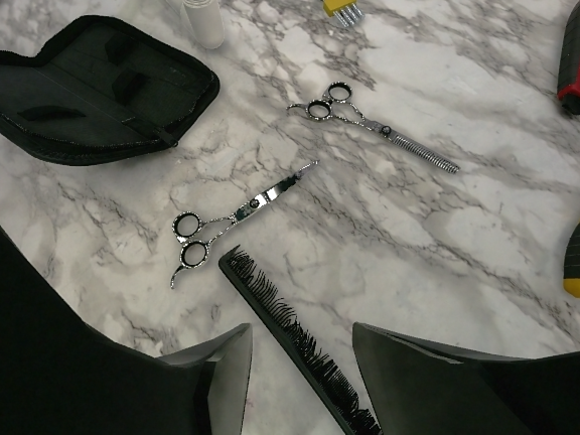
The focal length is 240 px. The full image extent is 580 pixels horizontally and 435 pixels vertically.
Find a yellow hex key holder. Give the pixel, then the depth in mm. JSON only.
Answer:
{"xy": [332, 10], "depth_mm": 271}

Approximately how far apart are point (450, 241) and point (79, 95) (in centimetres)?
39.8

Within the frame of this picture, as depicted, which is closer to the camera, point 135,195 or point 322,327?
point 322,327

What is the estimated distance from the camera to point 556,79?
0.24 m

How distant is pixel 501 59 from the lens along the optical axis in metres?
0.25

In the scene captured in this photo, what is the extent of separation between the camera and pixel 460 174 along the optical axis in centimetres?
22.0

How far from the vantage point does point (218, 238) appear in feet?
0.67

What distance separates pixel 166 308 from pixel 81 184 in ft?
0.51

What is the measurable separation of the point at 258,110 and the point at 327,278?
182 mm

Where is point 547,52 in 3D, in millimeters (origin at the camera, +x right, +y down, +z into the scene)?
(263, -169, 255)

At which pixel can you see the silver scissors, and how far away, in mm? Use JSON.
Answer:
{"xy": [440, 164], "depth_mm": 219}

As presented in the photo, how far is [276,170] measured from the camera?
226 millimetres

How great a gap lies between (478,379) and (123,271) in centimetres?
24.2

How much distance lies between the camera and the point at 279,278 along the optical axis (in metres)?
0.20

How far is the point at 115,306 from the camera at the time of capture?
0.20m

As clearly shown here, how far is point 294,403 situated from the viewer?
0.17m

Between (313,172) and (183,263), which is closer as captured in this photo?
(183,263)

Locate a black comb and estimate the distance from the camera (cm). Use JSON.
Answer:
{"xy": [336, 402], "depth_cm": 16.9}

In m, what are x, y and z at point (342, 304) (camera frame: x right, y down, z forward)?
(0.041, 0.070, 0.191)

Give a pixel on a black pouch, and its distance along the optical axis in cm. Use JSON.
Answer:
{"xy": [128, 110], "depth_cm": 24.7}

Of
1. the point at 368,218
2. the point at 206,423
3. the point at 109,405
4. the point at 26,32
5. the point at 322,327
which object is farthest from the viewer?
the point at 26,32
